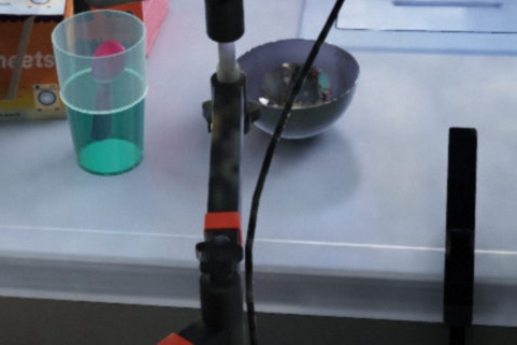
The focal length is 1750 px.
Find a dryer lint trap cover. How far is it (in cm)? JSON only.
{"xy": [459, 12], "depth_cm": 183.8}
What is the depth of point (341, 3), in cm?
104.7
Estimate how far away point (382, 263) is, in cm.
149.3
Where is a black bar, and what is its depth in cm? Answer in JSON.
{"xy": [464, 160], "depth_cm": 144.7}
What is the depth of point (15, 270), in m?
1.56
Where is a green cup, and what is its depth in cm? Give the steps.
Location: (116, 117)
Endpoints: (97, 9), (104, 176)
Apparent size = sqrt((104 - 97)^2 + (176 - 9)^2) = 167 px
Physical size ≈ 15.6 cm
Distance = focal length * physical size / apparent size = 1750 * 15.6 / 167 = 163.5 cm
